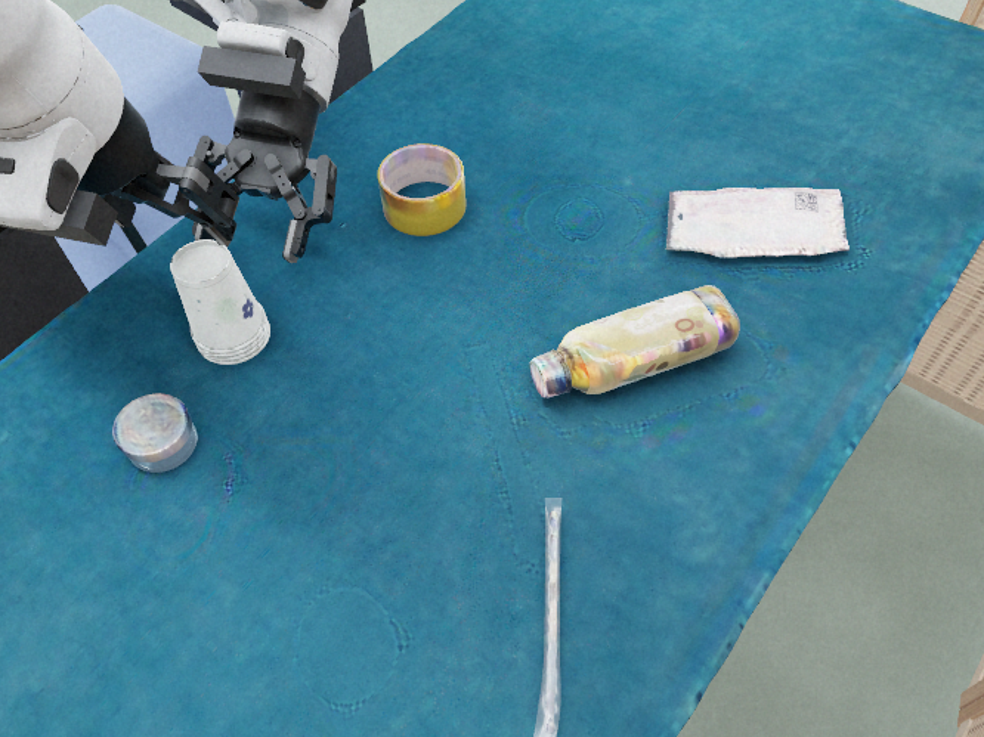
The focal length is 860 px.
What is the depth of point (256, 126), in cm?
81.0
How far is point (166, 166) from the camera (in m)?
0.617
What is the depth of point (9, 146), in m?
0.520
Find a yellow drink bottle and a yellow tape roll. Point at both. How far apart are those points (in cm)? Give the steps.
Yellow drink bottle: pixel (636, 334), depth: about 75.8 cm
Yellow tape roll: pixel (448, 213), depth: about 89.7 cm
Offset in the image plane: about 22.7 cm
Depth offset = 89.7 - 75.8 = 13.9 cm
Straight-line distance = sqrt(offset in the image plane^2 + depth offset^2) = sqrt(22.7^2 + 13.9^2) = 26.6 cm
